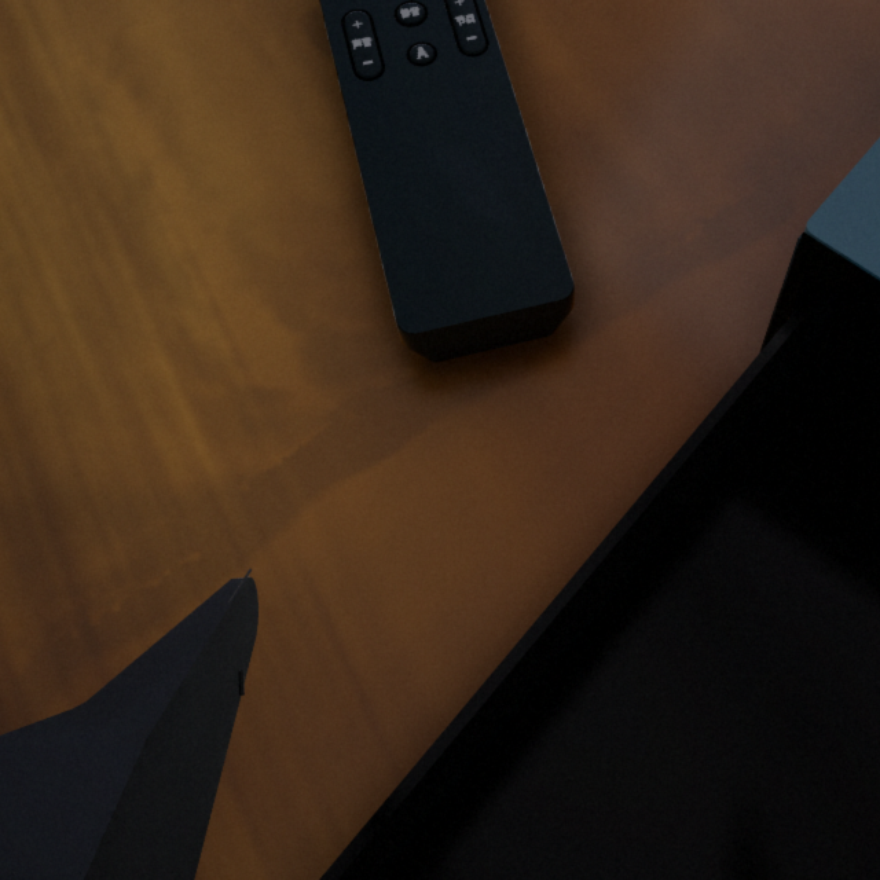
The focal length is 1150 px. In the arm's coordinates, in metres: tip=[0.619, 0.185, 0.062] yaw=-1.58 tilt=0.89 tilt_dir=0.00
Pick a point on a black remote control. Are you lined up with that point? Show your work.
Black remote control: at (470, 178)
Spot straight below the gripper: (592, 709)
Gap right in the image ≈ -0.025 m
Gap up in the image ≈ 0.110 m
Image right, in the arm's axes = (cos(yaw), sin(yaw)) = (cos(-1.58), sin(-1.58)) = (-0.009, -1.000)
Image up, in the arm's axes = (-sin(yaw), cos(yaw)) = (1.000, -0.009)
Move = gap right × image right + gap up × image up = -0.025 × (-0.009, -1.000) + 0.110 × (1.000, -0.009) = (0.110, 0.024) m
Target = tip + move = (0.619, 0.185) + (0.110, 0.024) = (0.729, 0.209) m
Length of the move = √(0.110² + 0.024²) = 0.113 m
Lined up (within 0.02 m)? 0.113 ≥ 0.02, so no
